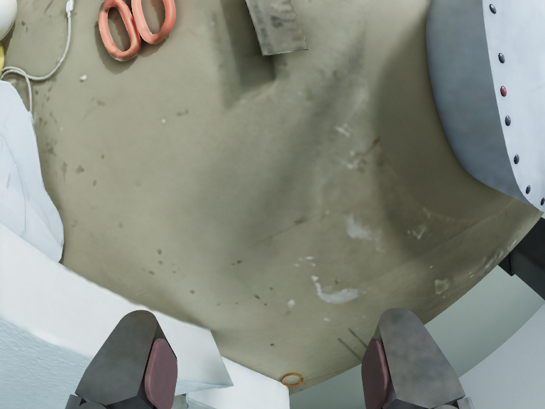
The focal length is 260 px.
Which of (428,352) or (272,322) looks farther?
(272,322)

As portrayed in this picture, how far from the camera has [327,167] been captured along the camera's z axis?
0.265 metres

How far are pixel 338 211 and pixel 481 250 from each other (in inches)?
10.32

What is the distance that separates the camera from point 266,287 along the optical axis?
314 mm

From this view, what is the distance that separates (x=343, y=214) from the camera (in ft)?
0.927

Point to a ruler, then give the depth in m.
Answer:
(269, 18), 0.194 m

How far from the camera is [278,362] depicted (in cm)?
36.8

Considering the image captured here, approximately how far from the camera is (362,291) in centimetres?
32.0

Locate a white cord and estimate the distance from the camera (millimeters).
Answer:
(68, 8), 181 millimeters

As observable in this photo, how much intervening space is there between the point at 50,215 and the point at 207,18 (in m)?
0.318

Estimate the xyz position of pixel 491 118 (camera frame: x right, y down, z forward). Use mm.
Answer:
(194, -76, 162)

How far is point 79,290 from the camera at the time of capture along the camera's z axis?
20.3cm

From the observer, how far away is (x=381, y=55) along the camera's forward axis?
0.735 ft

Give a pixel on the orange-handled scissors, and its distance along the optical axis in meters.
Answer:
(140, 16), 0.194 meters

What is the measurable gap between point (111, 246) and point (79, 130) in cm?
15.6

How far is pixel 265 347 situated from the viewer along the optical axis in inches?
13.95

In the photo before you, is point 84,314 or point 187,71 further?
point 187,71

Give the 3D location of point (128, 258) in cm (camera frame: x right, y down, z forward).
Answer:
(-19.0, 7.1, 30.0)

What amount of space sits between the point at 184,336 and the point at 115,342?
22.4cm

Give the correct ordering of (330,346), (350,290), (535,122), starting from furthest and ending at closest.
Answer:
1. (330,346)
2. (350,290)
3. (535,122)
